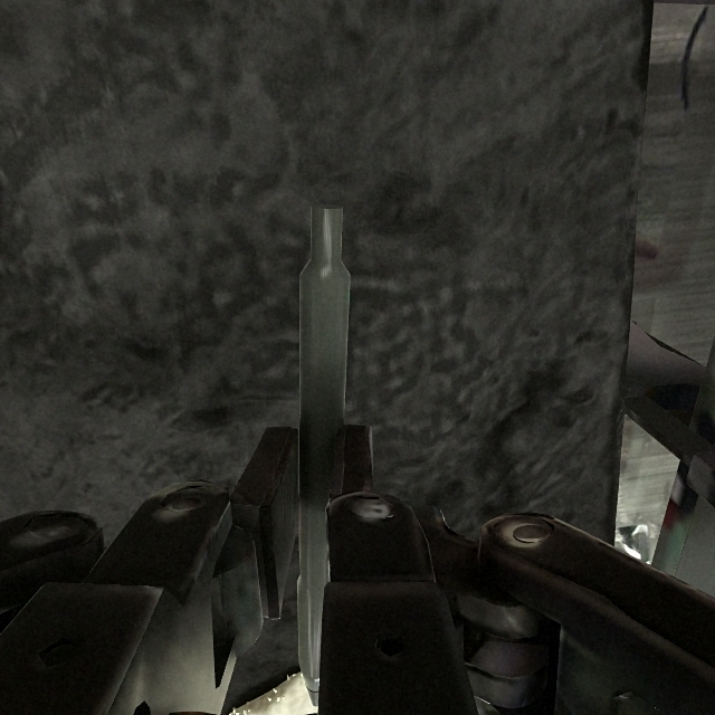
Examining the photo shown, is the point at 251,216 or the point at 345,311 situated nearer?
the point at 345,311

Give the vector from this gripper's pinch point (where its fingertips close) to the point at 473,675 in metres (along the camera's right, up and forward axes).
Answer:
(0.025, -0.013, -0.054)

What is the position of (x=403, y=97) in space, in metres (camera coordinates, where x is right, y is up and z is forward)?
(0.013, 0.072, 0.144)

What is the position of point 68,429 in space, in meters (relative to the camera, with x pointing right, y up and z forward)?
(-0.097, -0.024, 0.175)

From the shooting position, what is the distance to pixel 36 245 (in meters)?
0.150

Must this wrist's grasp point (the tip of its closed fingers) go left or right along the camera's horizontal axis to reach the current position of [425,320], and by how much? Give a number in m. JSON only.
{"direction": "right", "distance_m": 0.032}

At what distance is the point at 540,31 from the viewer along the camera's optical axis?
0.141m

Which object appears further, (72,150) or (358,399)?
(358,399)

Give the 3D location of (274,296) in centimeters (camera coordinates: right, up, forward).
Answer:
(-2.6, 1.9, 16.3)

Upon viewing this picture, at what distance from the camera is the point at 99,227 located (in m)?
0.149

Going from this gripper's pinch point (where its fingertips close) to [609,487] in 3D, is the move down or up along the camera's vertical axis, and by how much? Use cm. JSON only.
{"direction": "down", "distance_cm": 2.6}

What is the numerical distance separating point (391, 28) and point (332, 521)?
129 mm

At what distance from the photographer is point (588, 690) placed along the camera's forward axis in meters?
0.056

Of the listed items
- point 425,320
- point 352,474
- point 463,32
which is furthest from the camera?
point 425,320

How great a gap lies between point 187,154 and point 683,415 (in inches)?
19.34

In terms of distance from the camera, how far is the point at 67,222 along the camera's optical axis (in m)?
0.148

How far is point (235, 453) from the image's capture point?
18.6 cm

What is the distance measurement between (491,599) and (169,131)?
5.40 inches

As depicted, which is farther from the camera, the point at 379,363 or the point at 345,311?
the point at 379,363

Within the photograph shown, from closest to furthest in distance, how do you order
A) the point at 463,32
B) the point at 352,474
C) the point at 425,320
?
1. the point at 352,474
2. the point at 463,32
3. the point at 425,320

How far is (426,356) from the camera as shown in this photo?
0.581 ft

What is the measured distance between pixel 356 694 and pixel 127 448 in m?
0.162

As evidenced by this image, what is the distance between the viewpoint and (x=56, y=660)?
40mm

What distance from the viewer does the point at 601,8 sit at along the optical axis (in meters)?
0.141

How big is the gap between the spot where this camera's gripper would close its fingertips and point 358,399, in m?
0.063

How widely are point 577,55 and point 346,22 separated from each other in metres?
0.065

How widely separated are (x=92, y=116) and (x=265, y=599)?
0.421 ft
